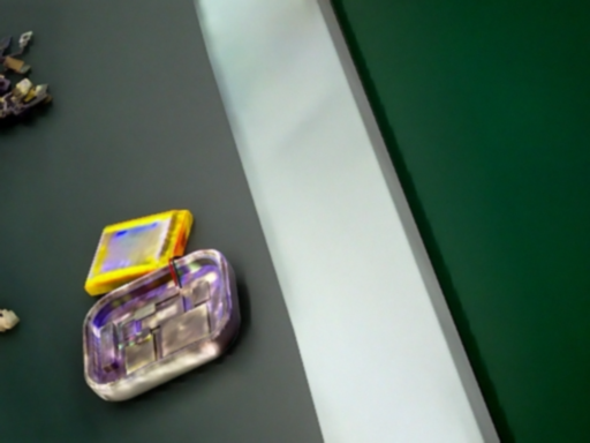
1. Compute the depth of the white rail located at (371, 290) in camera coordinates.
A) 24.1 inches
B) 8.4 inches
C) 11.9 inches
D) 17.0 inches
A
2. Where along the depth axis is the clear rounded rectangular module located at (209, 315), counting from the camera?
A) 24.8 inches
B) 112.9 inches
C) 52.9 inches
A
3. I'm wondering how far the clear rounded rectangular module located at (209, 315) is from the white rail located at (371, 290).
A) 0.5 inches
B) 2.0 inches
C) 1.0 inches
B
